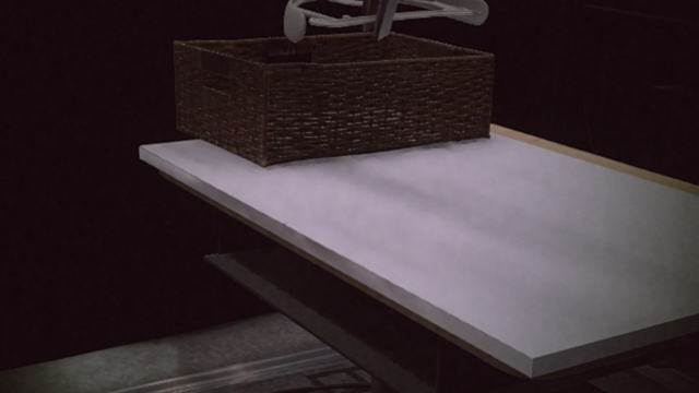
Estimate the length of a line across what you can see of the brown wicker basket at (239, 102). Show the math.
Real size ≈ 45.2 cm
Edge pixels: (175, 106), (492, 91)
Apparent size = √((492 - 175)² + (106 - 91)²) = 317 px
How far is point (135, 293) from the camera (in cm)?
246.2
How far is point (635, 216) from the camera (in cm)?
126.7
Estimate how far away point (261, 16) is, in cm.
247.8
